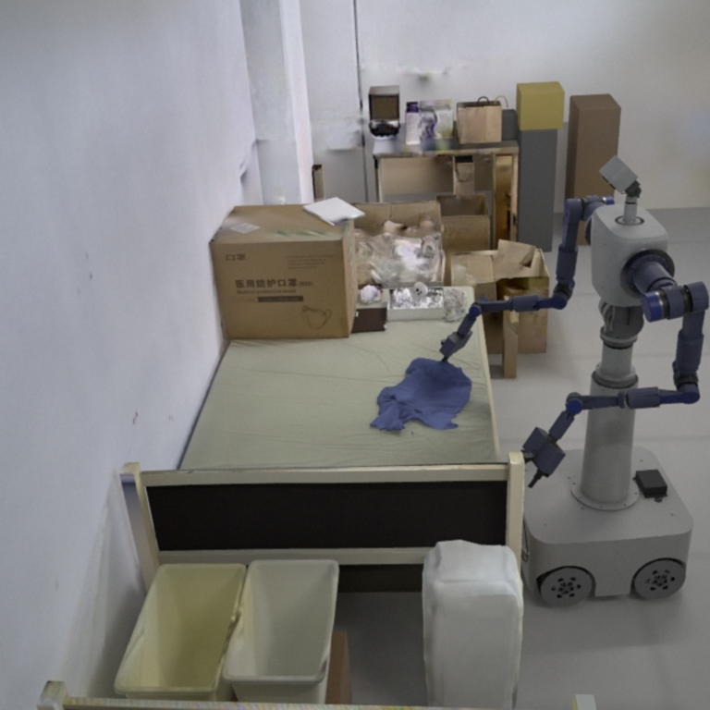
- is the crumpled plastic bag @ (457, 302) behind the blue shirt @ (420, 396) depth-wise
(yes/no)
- Yes
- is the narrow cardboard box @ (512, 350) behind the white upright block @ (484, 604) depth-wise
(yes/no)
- Yes
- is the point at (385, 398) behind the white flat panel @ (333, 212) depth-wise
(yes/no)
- No
